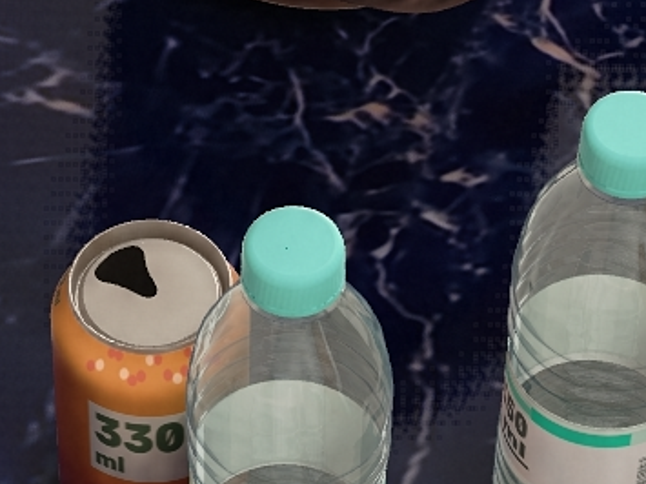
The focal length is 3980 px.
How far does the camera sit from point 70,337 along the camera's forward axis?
1.300 meters

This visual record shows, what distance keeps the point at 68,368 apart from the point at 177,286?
0.147 ft

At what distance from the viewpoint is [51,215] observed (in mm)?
1468

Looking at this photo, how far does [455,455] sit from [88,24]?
24.2 cm

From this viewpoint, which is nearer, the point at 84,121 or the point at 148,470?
the point at 148,470

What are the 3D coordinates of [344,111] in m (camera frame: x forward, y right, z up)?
(1.502, 0.008, 0.049)

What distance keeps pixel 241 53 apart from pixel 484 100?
0.095 metres

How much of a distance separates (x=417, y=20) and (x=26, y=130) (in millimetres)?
159

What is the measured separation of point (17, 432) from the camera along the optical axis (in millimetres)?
1408

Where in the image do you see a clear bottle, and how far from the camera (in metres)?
(632, 302), 1.243 metres

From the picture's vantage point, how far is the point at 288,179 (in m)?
1.482

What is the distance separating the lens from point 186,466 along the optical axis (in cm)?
133.1

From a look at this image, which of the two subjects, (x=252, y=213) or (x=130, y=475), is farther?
(x=252, y=213)

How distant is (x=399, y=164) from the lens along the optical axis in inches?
58.54

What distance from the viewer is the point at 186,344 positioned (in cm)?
128.8

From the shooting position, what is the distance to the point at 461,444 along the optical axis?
4.624 feet

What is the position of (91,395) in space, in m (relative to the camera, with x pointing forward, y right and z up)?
(1.305, -0.076, -0.050)
